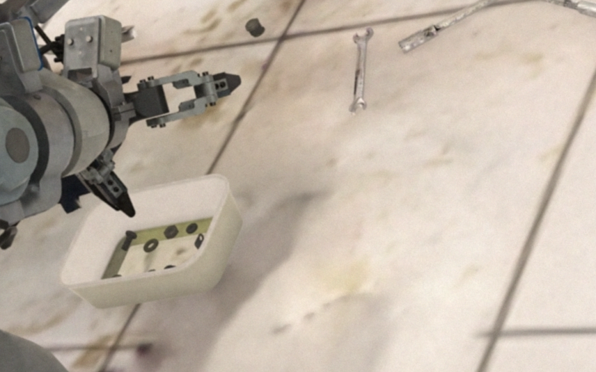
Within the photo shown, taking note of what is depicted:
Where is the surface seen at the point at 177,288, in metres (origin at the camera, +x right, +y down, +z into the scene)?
(-0.116, 0.099, 1.875)

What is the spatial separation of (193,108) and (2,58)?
0.585ft

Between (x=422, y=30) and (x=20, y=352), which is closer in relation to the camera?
(x=20, y=352)

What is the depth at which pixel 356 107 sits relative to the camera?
1.963 metres

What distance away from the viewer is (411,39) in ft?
6.490

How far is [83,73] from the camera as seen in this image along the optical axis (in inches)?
62.68

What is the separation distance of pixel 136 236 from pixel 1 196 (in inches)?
22.63

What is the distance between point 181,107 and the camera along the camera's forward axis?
159.7cm

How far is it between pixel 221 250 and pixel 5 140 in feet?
1.632

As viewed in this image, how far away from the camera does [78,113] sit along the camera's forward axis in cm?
150.3

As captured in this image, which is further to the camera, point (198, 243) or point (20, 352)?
point (198, 243)

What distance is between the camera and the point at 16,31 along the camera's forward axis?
58.46 inches

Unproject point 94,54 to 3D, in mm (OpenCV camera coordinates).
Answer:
(-164, -106, 1560)

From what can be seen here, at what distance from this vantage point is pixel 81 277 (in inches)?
77.24

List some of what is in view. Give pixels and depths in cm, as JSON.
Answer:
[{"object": "silver wrench", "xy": [359, 77], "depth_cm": 199.5}]

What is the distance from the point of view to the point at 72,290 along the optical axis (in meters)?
1.925

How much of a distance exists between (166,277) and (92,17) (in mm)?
369
